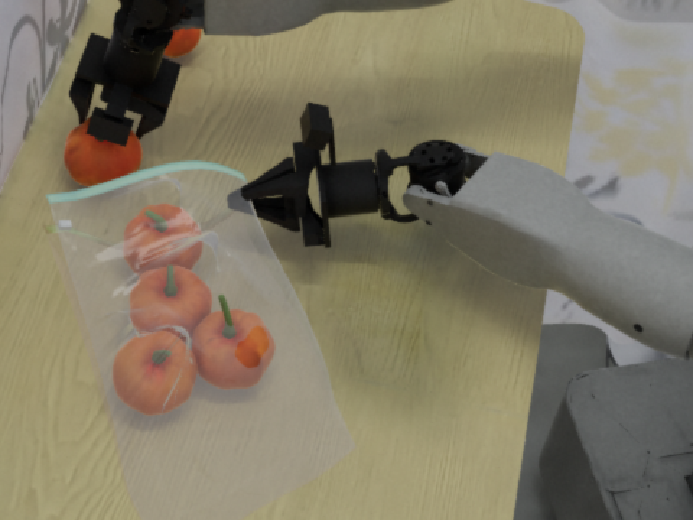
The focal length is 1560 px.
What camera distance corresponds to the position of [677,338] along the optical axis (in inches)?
58.94

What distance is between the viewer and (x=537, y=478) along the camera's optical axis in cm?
241.3

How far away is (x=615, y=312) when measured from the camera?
152.2 centimetres

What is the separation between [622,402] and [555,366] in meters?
0.339

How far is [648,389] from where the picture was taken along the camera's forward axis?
223.1 centimetres

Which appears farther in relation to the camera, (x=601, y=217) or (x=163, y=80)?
(x=163, y=80)

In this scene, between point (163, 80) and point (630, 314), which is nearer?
point (630, 314)

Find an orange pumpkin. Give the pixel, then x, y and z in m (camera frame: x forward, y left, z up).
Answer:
[251, 353], at (1.530, 0.092, -0.091)

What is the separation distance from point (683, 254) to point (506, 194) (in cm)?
18.6

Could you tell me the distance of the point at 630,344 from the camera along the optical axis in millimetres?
2575

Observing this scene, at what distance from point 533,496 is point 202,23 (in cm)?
109.0

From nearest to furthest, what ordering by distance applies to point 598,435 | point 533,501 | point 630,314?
1. point 630,314
2. point 598,435
3. point 533,501

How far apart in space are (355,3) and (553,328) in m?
1.120

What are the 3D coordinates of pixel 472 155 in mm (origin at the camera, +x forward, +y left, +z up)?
(1641, -133, 110)

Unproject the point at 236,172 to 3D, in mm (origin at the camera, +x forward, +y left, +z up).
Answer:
(1628, 115, 91)

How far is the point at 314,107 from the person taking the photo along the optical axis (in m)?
1.576

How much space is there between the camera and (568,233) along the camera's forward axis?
154.1 cm

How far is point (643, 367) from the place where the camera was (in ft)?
7.396
